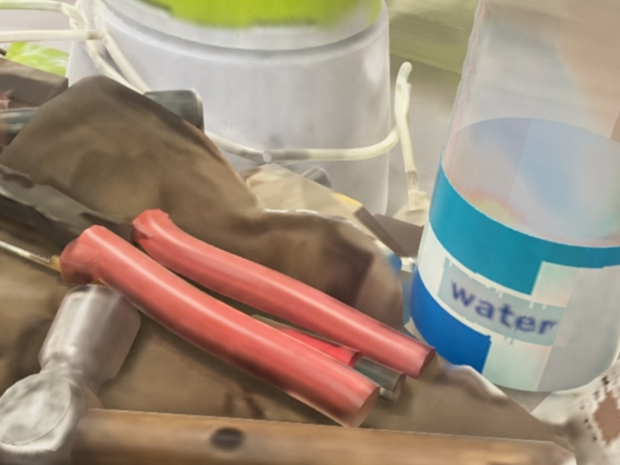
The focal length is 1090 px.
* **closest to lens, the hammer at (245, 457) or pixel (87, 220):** the hammer at (245, 457)
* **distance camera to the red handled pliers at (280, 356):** 13.9 inches
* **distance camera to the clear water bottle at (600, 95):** 12.5 inches
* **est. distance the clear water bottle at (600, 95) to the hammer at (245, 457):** 6.0 inches
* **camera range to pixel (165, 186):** 17.2 inches
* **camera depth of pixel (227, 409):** 14.1 inches
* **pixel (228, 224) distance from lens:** 17.0 inches
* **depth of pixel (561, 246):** 13.7 inches
